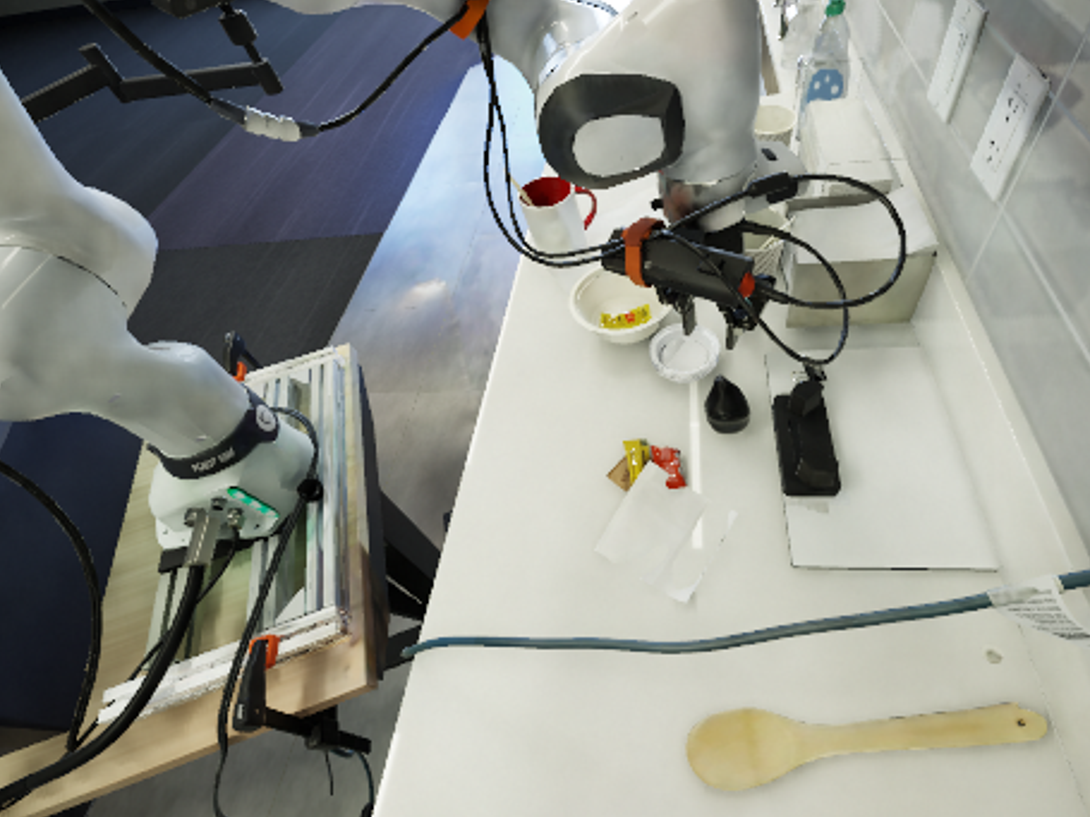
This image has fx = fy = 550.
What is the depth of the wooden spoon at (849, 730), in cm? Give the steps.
Real size ≈ 28.7 cm
Edge pixels: (687, 758), (1015, 702)
Apparent size = √((1015 - 687)² + (758 - 702)²) = 333 px
Distance = focal length · real size / apparent size = 550 · 28.7 / 333 = 47.4 cm
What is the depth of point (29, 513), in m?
0.680
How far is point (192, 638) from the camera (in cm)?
67.9
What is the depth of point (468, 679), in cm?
54.9
